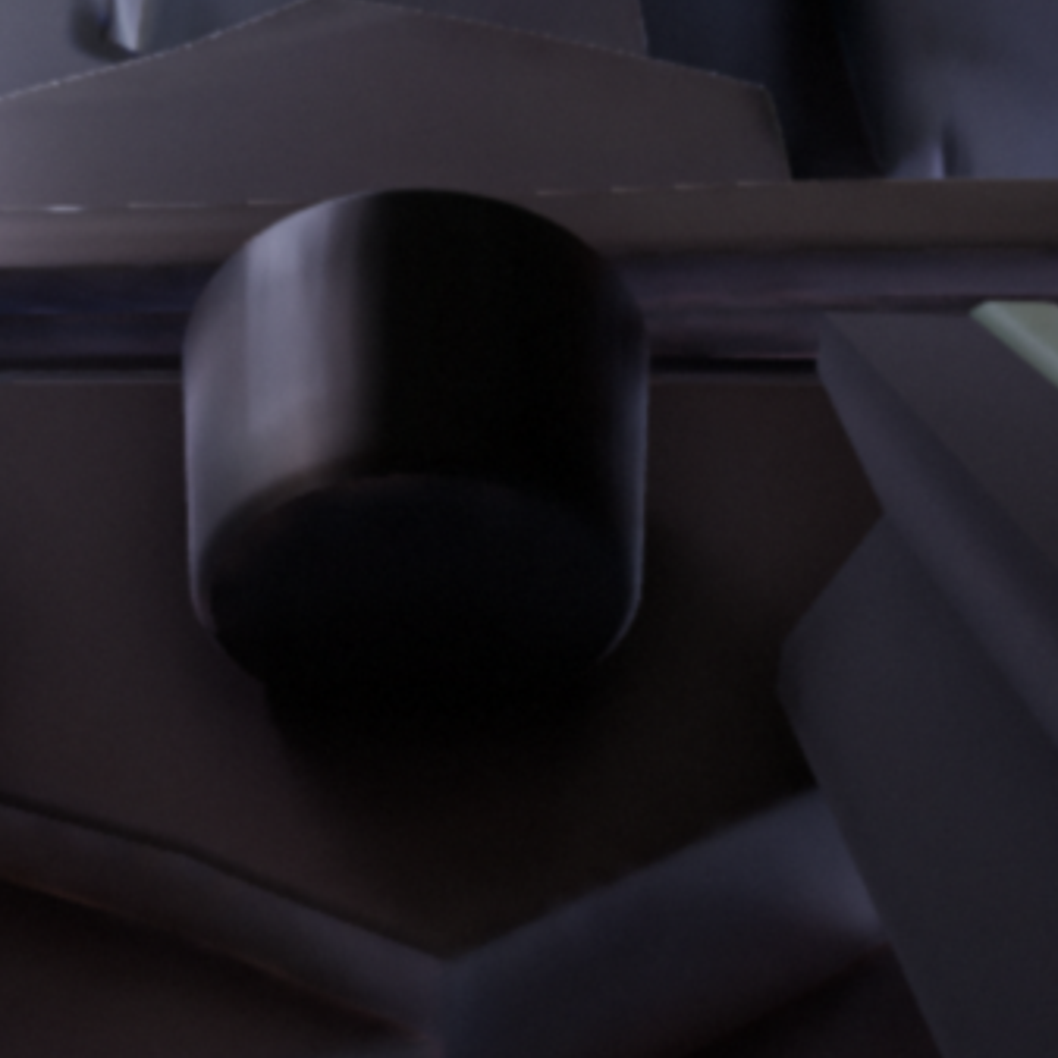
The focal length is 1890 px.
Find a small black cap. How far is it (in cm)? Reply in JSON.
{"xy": [437, 409], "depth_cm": 9.8}
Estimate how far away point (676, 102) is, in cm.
15.2
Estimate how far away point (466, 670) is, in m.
0.11
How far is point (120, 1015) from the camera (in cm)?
11.0
